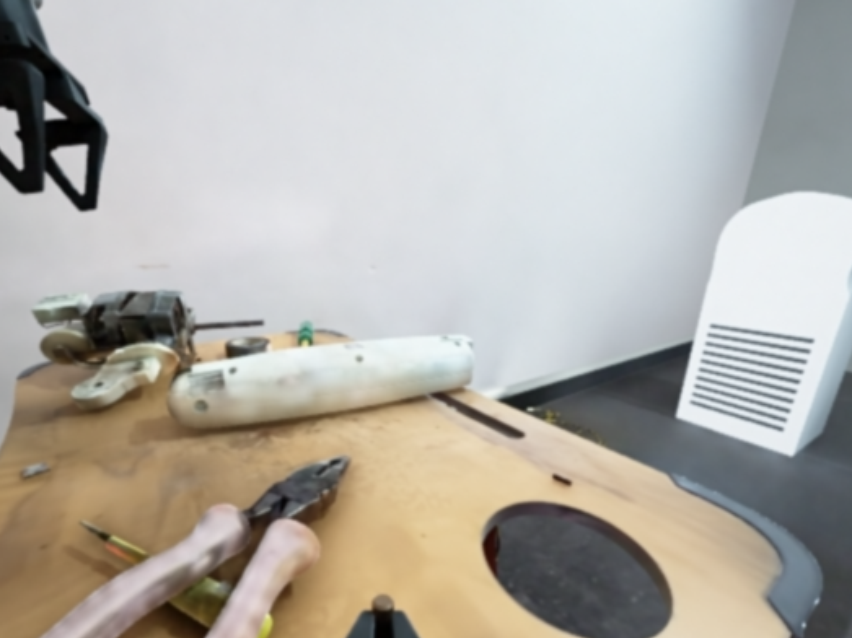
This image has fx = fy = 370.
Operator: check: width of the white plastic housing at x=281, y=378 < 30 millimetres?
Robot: no
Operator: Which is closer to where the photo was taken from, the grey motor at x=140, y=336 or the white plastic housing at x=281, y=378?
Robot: the white plastic housing
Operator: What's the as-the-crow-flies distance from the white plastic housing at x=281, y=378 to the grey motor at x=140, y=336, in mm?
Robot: roughly 208 millimetres
